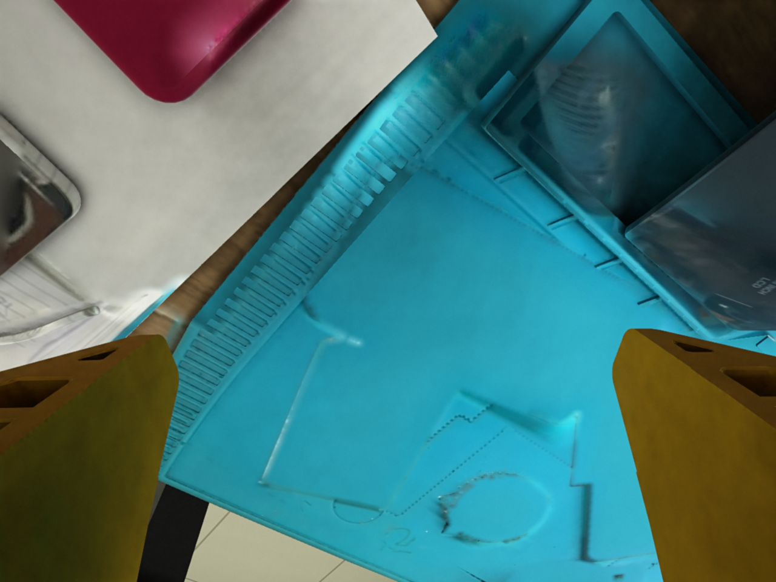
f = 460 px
Would you say the surface at (267,3) is less than 0.2 metres from the gripper's fingertips?
A) No
B) Yes

B)

How far forward, along the gripper's axis, is the surface at (302,306) from the tips of the jaws?
A) 0.08 metres
B) 0.15 metres

A)

From where this photo was taken, how far away is the surface at (213,232)?
A) 0.17 metres
B) 0.28 metres
C) 0.10 metres
D) 0.47 metres

A)

In this wrist-cam shot, is the surface at (213,232) on the left or the right side of the fingers?
A) right
B) left

B)

